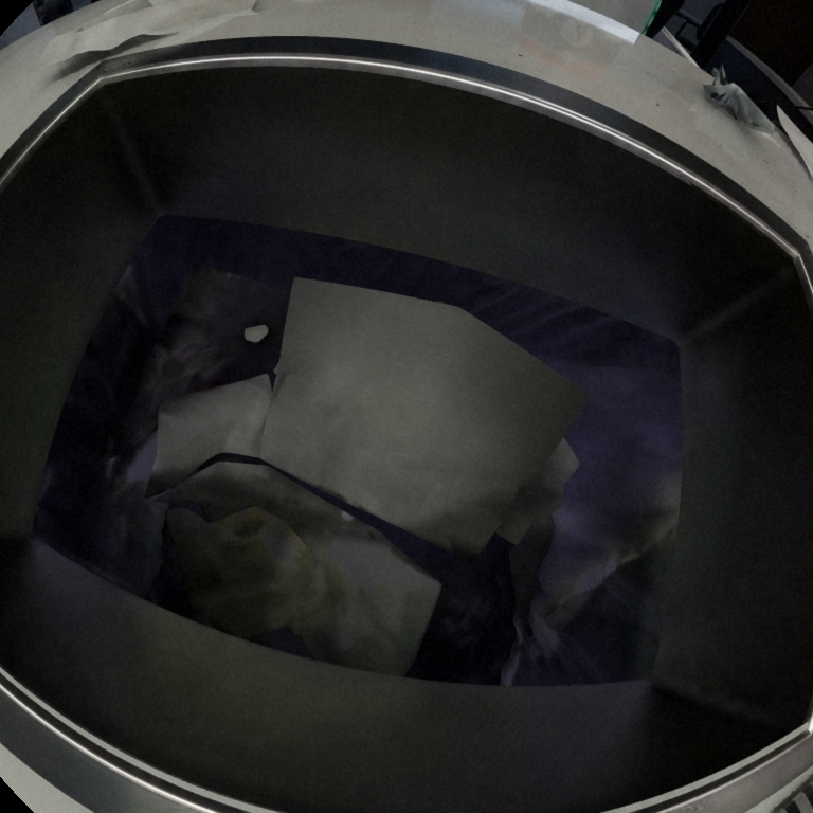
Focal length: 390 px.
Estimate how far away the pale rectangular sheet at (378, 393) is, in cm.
22.7
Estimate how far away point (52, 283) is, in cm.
8.6
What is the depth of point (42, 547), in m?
0.086
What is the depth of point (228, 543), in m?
0.210
